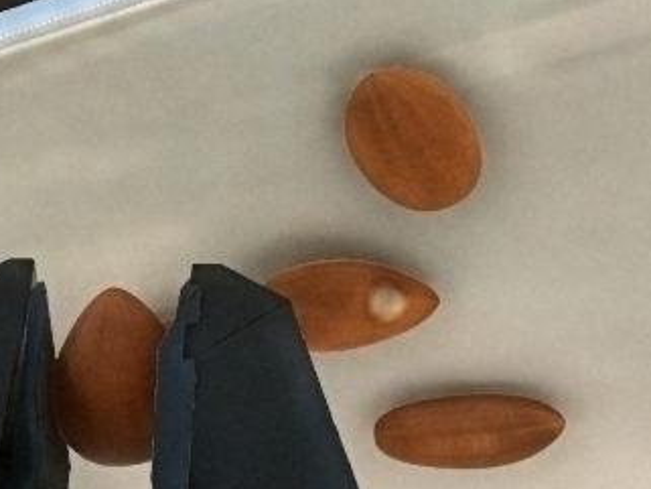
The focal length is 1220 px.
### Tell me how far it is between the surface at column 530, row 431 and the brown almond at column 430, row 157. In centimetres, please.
Approximately 4.3 centimeters

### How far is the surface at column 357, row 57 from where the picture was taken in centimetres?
Approximately 12.8 centimeters

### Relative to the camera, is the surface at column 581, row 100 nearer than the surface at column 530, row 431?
Yes

